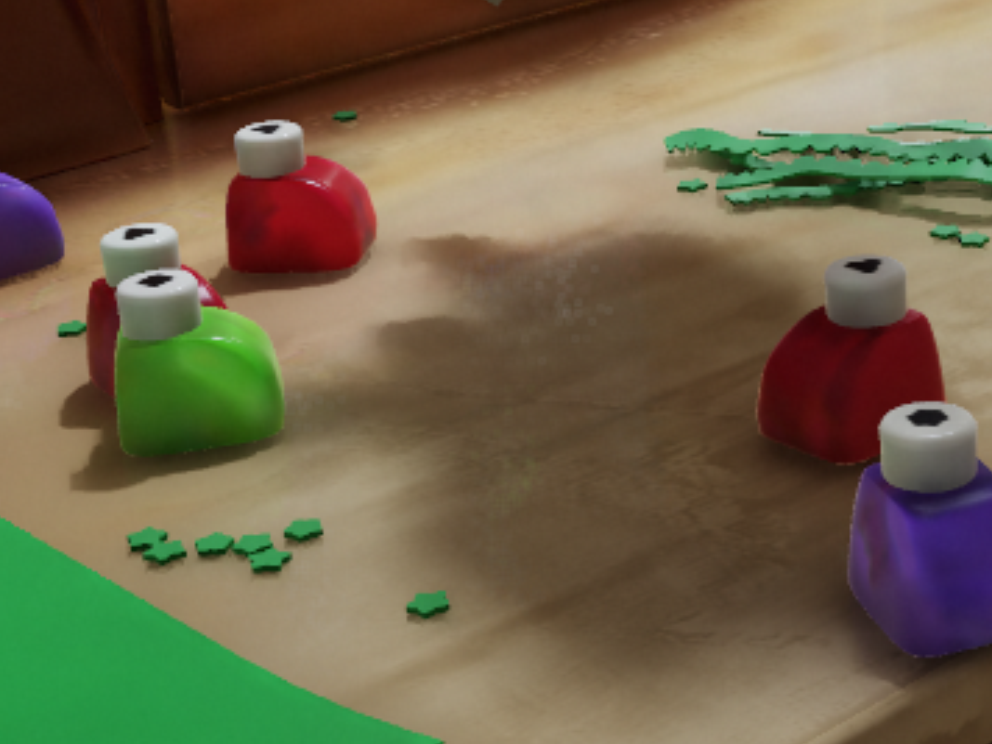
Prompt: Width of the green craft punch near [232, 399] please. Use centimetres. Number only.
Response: 3.1

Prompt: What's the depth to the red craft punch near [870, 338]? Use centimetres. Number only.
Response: 42.8

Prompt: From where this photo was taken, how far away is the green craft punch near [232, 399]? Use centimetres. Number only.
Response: 44.7

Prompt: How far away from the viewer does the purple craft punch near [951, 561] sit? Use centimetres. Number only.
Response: 35.8

